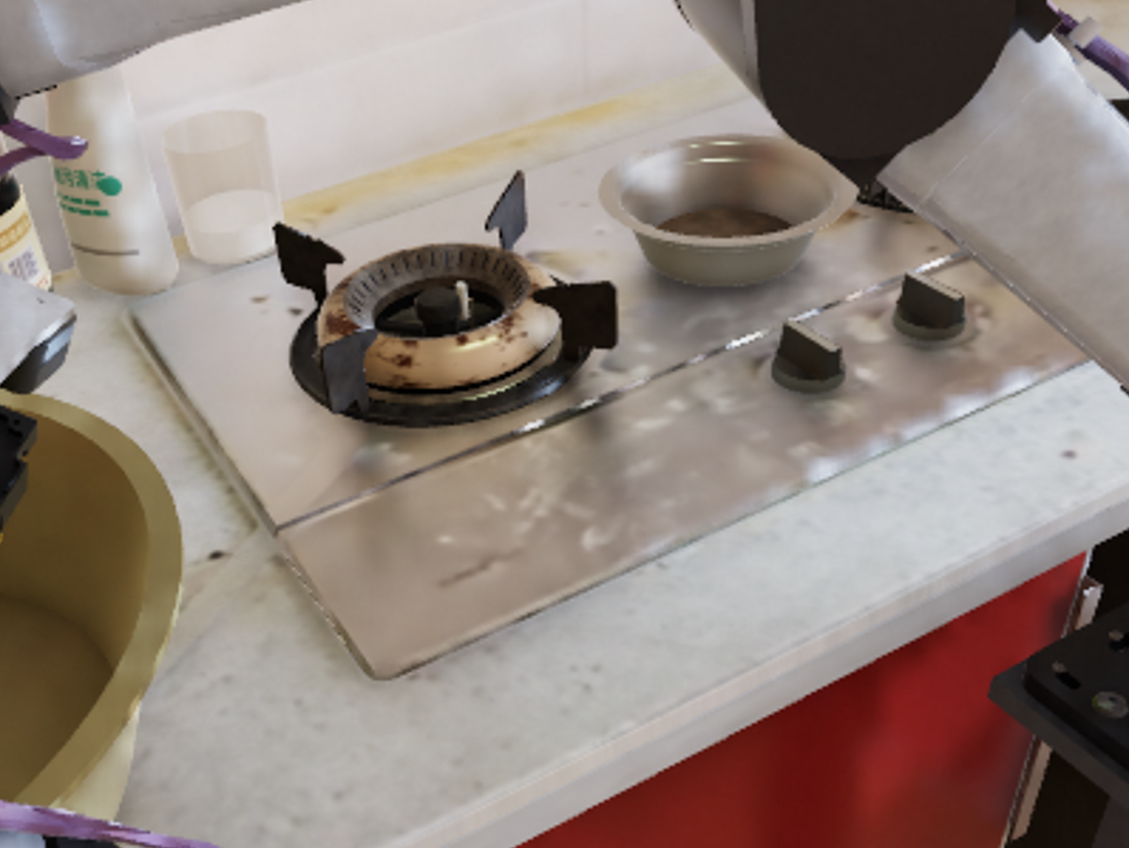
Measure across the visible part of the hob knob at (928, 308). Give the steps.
Physical size ≈ 4.3 cm
Edge pixels: (896, 298), (967, 321)
Apparent size = √((967 − 896)² + (321 − 298)²) = 75 px
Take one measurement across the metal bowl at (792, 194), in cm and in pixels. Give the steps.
Physical size ≈ 14.7 cm
Edge pixels: (604, 209), (847, 209)
Apparent size = 847 − 604 = 243 px
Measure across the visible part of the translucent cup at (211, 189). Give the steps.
Physical size ≈ 7.2 cm
Edge pixels: (176, 199), (274, 174)
Apparent size = √((274 − 176)² + (199 − 174)²) = 101 px
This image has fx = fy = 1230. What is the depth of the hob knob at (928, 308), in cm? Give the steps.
Distance from the camera = focal length × physical size ÷ apparent size = 1230 × 4.3 ÷ 75 = 70.5 cm
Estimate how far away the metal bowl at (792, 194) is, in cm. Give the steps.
Distance from the camera = focal length × physical size ÷ apparent size = 1230 × 14.7 ÷ 243 = 74.4 cm
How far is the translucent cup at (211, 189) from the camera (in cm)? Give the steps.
Distance from the camera = focal length × physical size ÷ apparent size = 1230 × 7.2 ÷ 101 = 87.7 cm
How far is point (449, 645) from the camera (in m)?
0.566
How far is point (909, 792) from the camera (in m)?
0.714
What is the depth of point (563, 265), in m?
0.826
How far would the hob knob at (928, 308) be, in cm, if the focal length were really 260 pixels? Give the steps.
Distance from the camera = focal length × physical size ÷ apparent size = 260 × 4.3 ÷ 75 = 14.9 cm
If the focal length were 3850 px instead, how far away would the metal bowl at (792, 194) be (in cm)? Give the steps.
Distance from the camera = focal length × physical size ÷ apparent size = 3850 × 14.7 ÷ 243 = 232.9 cm
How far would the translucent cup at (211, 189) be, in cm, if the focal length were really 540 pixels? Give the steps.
Distance from the camera = focal length × physical size ÷ apparent size = 540 × 7.2 ÷ 101 = 38.5 cm
